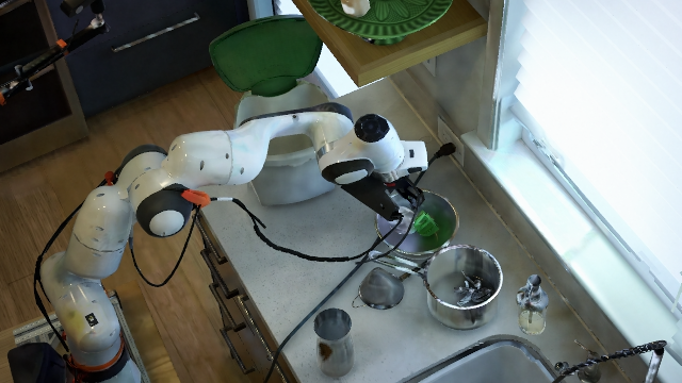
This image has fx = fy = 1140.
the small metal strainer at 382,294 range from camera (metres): 2.59
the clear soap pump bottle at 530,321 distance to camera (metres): 2.49
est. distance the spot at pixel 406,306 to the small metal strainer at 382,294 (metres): 0.07
